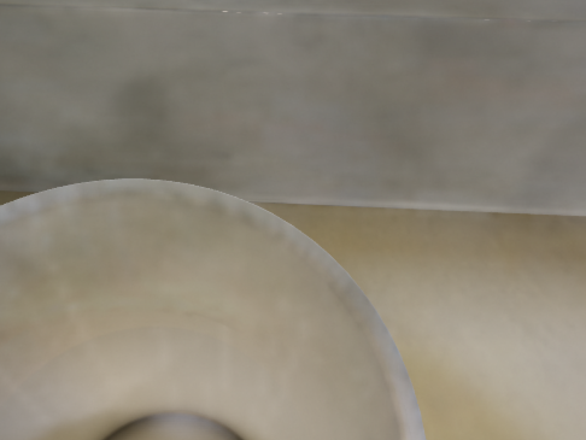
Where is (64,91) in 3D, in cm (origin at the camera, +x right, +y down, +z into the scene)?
(-8.3, -4.7, 21.7)

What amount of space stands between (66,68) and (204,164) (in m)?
0.068

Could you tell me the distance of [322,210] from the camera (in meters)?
0.276

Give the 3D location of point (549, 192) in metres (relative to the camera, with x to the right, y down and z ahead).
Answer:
(0.107, -0.012, 0.266)

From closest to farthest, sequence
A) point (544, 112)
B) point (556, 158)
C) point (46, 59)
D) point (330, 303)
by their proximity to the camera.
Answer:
1. point (330, 303)
2. point (46, 59)
3. point (544, 112)
4. point (556, 158)

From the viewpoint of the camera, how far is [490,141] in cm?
23.9

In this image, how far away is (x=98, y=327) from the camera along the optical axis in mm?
132

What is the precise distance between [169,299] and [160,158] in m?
0.133

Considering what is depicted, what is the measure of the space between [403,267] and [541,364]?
0.206 feet

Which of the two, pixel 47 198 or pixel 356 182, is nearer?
pixel 47 198

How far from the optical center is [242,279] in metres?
0.112

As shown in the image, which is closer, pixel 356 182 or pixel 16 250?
pixel 16 250

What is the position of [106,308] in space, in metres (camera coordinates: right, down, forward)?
(-0.039, 0.018, 0.127)

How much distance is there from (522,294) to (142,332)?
0.575 ft

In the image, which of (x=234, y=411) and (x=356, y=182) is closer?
(x=234, y=411)

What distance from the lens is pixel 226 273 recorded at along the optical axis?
113 mm

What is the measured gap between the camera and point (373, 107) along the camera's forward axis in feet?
0.736

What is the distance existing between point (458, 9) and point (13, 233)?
152 millimetres

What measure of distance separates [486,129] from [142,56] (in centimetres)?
12.8

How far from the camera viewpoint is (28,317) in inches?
4.57

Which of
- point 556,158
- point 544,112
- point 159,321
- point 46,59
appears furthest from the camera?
point 556,158

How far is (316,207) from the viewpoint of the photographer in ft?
0.907

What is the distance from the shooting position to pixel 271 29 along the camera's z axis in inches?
7.65
